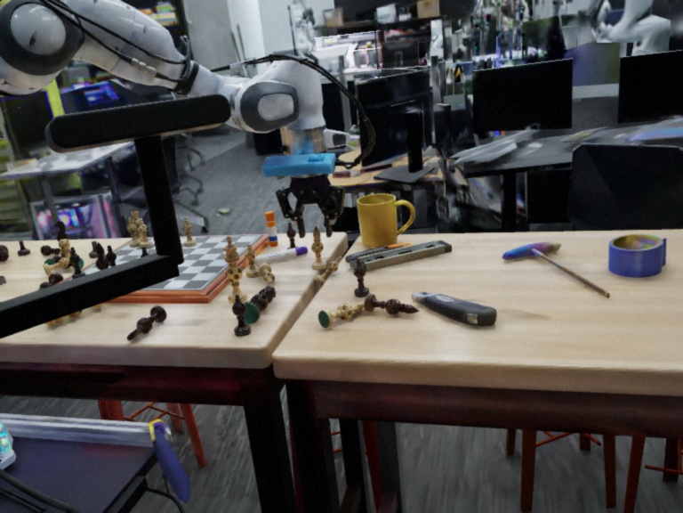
**Question:** Camera distance of the point at (621, 457) in feet? Digits only.
**Answer:** 7.2

**Question:** Camera distance of the yellow mug seen at (383, 226) in feet? Digits only.
**Answer:** 4.6

**Question:** Camera distance of the hex key seen at (516, 253) in feet? Digits only.
**Answer:** 4.1

**Question:** Camera distance of the point at (91, 4) in feet? Digits only.
**Answer:** 3.2

**Question:** Camera distance of the point at (360, 222) in feet? Digits only.
**Answer:** 4.7

